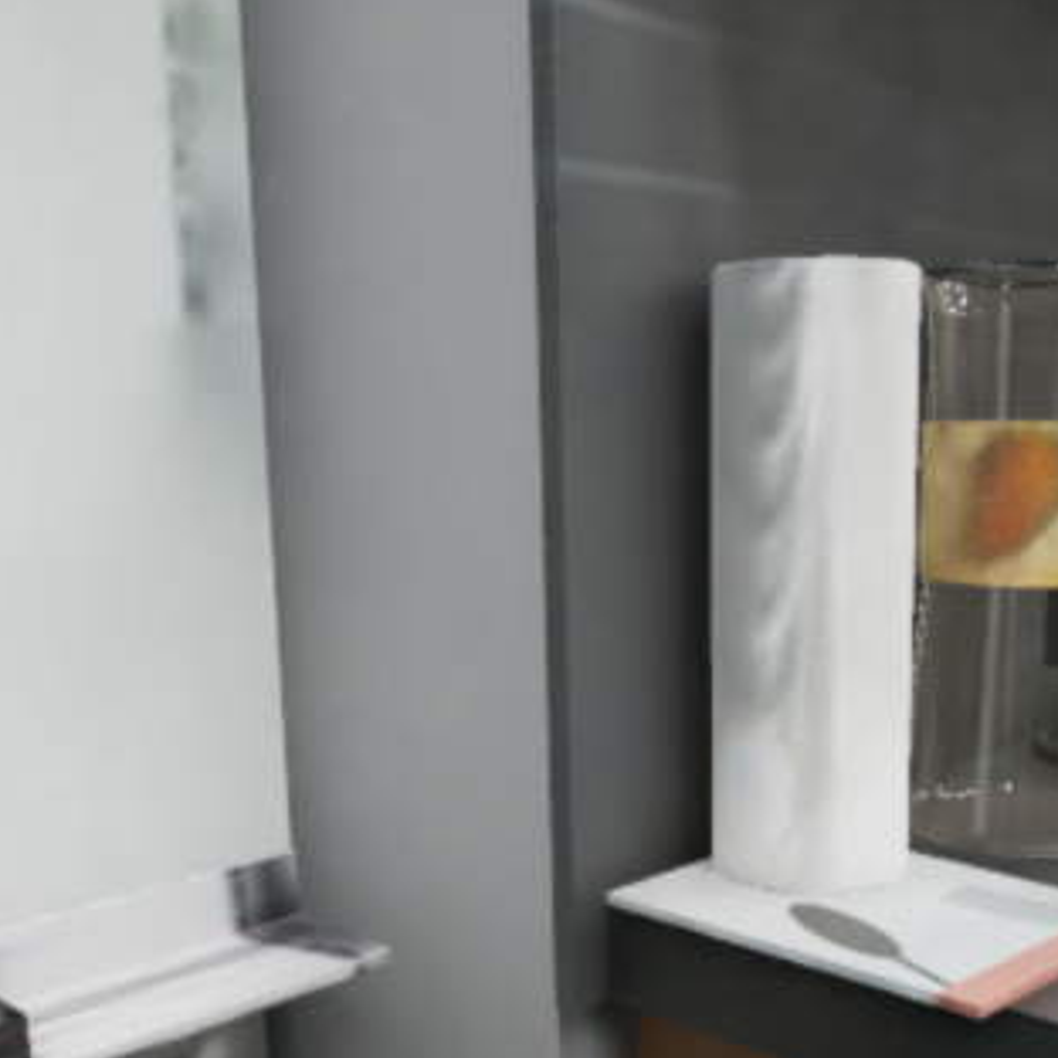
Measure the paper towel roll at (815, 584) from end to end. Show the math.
True size ≈ 20.3 cm
Edges: (815, 257), (815, 894)
Size in the image = 894 − 257 = 637 px
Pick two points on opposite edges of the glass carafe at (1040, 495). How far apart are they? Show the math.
True size ≈ 20.9 cm
Edges: (1032, 857), (1046, 261)
Size in the image = √((1046 − 1032)² + (857 − 261)²) = 596 px
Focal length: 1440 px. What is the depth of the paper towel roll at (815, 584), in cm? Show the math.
Depth = focal length × true size / size in the image = 1440 × 20.3 / 637 = 45.9 cm
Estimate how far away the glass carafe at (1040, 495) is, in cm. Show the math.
Depth = focal length × true size / size in the image = 1440 × 20.9 / 596 = 50.5 cm
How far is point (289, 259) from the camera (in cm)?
53.7
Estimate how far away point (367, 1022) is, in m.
0.578
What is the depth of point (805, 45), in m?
0.526
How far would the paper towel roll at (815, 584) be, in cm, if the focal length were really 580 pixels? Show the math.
Depth = focal length × true size / size in the image = 580 × 20.3 / 637 = 18.5 cm
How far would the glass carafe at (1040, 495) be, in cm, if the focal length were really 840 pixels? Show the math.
Depth = focal length × true size / size in the image = 840 × 20.9 / 596 = 29.5 cm
